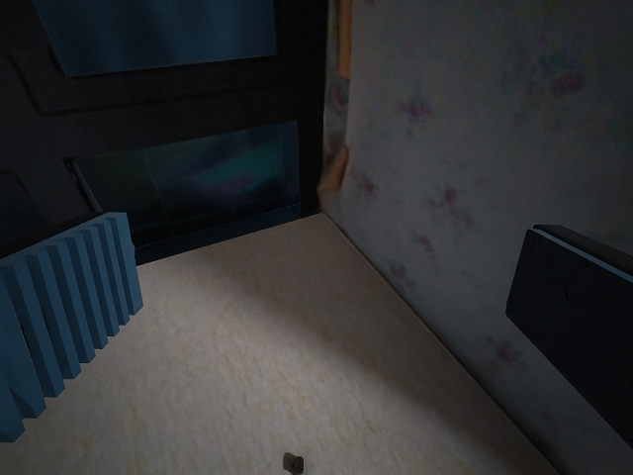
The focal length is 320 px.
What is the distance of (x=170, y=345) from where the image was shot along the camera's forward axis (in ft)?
1.90

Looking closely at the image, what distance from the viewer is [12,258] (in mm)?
48

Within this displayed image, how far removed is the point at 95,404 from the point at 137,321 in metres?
0.15

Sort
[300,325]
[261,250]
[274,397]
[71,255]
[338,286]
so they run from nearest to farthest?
[71,255] < [274,397] < [300,325] < [338,286] < [261,250]

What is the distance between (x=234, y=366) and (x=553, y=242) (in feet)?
1.87

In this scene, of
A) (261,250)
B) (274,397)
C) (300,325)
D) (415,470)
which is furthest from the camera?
(261,250)

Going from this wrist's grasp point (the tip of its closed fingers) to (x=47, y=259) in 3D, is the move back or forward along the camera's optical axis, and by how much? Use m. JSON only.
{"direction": "back", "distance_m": 0.024}

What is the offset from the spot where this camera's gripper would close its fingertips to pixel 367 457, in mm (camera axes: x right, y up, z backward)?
(71, -305, -382)

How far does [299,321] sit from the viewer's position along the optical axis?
622mm

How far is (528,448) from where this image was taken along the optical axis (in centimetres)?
46.9

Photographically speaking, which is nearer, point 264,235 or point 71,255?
point 71,255

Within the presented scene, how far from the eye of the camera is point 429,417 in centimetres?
49.9

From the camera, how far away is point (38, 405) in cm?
5.0

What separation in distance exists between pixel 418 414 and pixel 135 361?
0.48 metres

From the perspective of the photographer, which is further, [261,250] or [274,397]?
[261,250]

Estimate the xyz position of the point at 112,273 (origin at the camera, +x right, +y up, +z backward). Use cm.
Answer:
(-4.3, -0.8, -6.8)

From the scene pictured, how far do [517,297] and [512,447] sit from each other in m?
0.55

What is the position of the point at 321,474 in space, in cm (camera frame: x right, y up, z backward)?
(0.7, -32.5, -44.3)

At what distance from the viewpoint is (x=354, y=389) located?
52.8 centimetres

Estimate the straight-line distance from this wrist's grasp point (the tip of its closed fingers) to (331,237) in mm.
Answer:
727

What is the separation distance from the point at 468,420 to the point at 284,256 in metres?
0.46

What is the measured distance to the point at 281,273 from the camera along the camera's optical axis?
71.0 cm

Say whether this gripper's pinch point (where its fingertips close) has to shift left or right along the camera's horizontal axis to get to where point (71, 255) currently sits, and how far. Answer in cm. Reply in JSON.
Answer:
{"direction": "left", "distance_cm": 4.5}

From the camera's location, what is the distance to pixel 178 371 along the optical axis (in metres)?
0.55

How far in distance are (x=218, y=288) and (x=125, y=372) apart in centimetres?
21.4

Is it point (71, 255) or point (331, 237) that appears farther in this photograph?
point (331, 237)

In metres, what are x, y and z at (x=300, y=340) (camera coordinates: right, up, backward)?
(-0.030, -0.189, -0.591)
